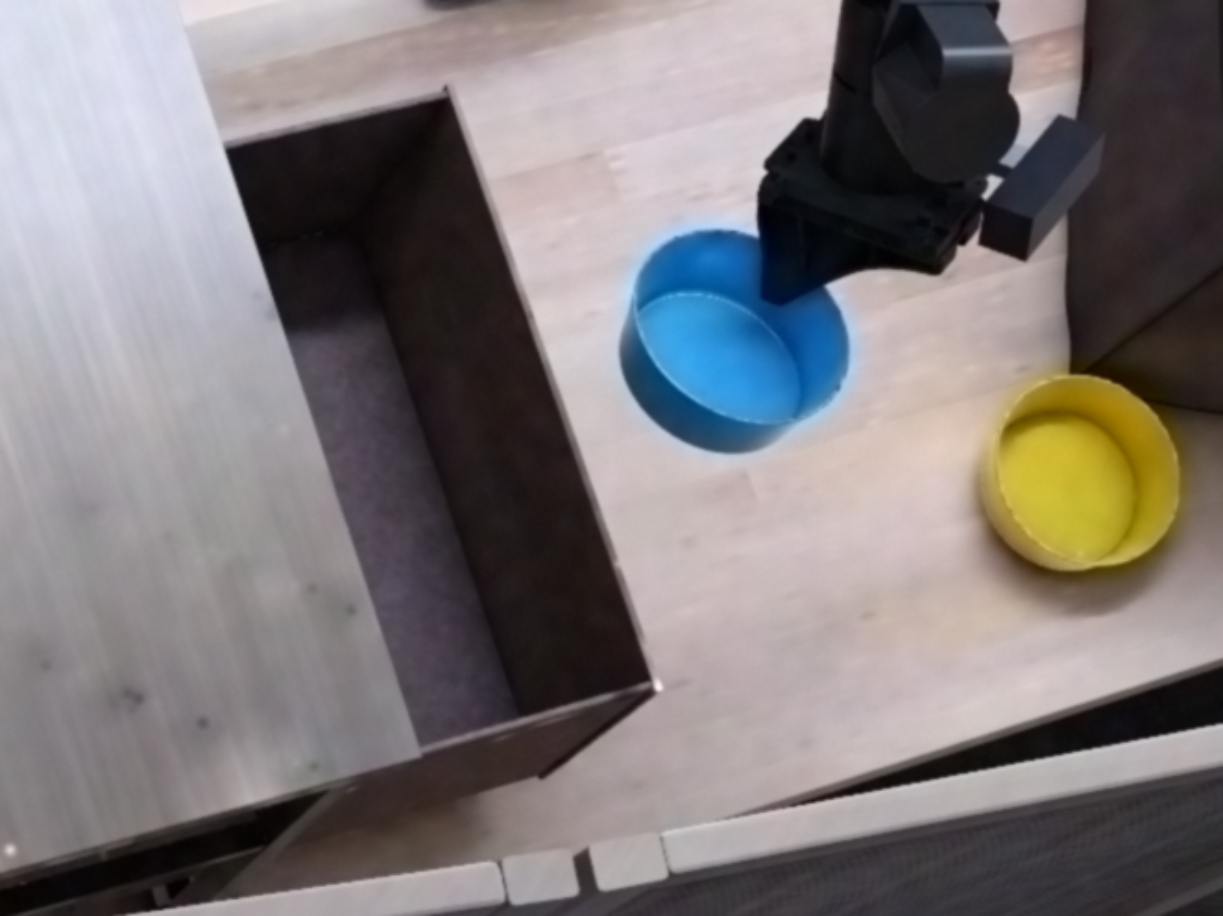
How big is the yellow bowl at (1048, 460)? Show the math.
Actual size ≈ 11.7 cm
Edge pixels: (980, 472), (1180, 472)
Size in the image = 1180 - 980 = 200 px
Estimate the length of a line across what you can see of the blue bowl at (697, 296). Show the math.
Actual size ≈ 11.2 cm
Edge pixels: (637, 278), (816, 412)
Size in the image = sqrt((816 - 637)^2 + (412 - 278)^2) = 224 px
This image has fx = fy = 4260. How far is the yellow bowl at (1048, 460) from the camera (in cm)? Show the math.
Distance = focal length * actual size / size in the image = 4260 * 11.7 / 200 = 249.2 cm
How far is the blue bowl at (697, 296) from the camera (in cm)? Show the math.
Distance = focal length * actual size / size in the image = 4260 * 11.2 / 224 = 213.0 cm
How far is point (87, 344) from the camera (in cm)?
189.2
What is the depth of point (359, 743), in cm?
186.7
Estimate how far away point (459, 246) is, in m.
2.27
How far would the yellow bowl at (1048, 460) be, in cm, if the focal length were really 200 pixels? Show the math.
Distance = focal length * actual size / size in the image = 200 * 11.7 / 200 = 11.7 cm
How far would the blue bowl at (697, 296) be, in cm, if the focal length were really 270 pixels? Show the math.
Distance = focal length * actual size / size in the image = 270 * 11.2 / 224 = 13.5 cm
